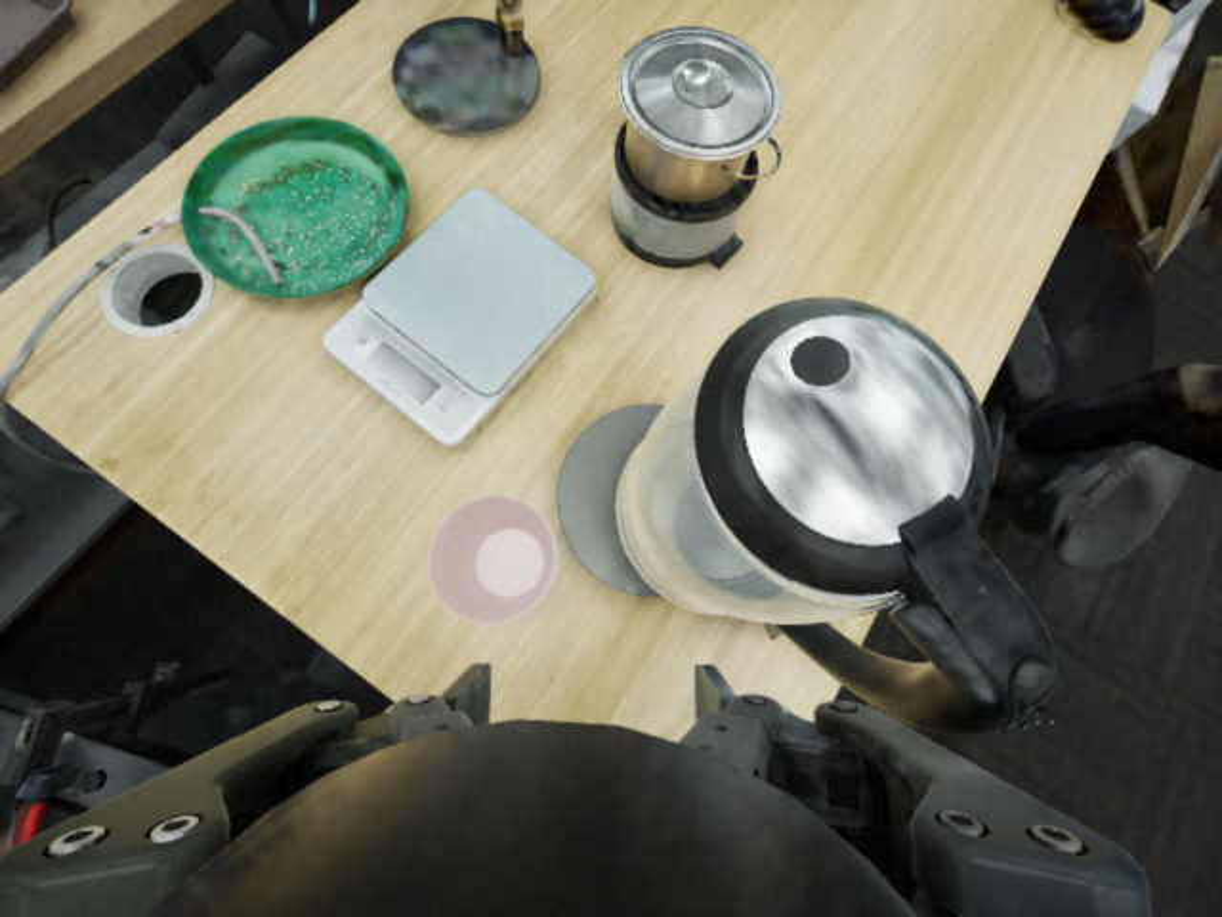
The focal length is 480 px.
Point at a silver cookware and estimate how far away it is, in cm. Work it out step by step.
Pixel: (695, 92)
Opposite edges: (621, 92), (780, 92)
Size in pixels = 780 - 621 = 159 px
Actual size ~ 12.0 cm
Distance from the camera = focal length * actual size / size in pixels = 480 * 12.0 / 159 = 36.2 cm
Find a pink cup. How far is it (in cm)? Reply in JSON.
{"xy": [508, 551], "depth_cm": 37.1}
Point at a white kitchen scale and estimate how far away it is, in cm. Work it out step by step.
Pixel: (459, 350)
Opposite edges: (384, 398), (536, 229)
Size in pixels = sqrt((536 - 384)**2 + (398 - 229)**2) = 227 px
Actual size ~ 20.1 cm
Distance from the camera = focal length * actual size / size in pixels = 480 * 20.1 / 227 = 42.5 cm
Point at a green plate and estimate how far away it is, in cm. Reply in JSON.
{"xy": [325, 226], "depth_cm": 44.6}
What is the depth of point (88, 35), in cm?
58.5
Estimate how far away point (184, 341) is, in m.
0.413
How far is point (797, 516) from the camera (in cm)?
17.5
